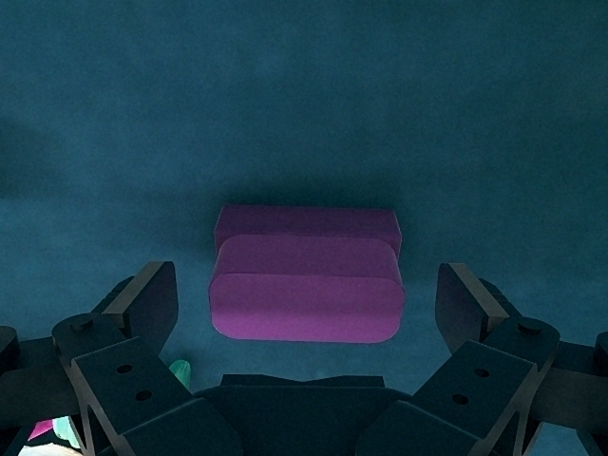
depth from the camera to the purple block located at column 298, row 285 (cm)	13.9
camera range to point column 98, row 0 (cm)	13.2
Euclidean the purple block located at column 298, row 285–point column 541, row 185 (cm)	9.6
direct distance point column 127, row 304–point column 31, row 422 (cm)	3.2
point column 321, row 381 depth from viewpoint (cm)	8.6
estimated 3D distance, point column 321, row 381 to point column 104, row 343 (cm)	4.6
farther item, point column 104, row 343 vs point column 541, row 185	point column 541, row 185
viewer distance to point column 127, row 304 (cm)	11.3
